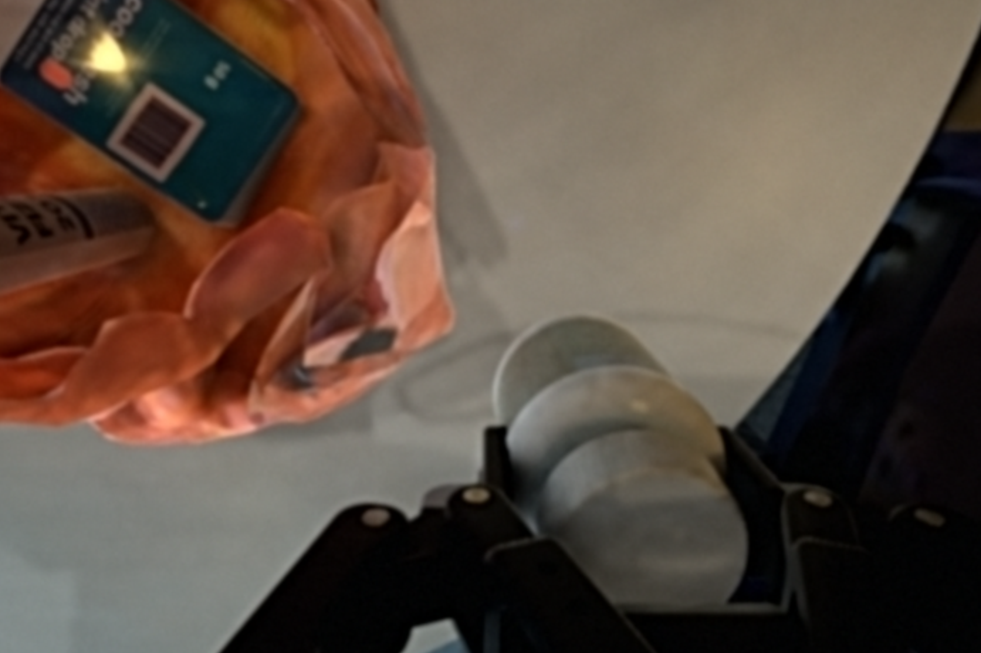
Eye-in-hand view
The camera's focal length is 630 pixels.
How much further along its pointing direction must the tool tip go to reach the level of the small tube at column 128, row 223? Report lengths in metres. 0.097 m
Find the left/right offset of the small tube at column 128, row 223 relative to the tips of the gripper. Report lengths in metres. Left 0.168 m
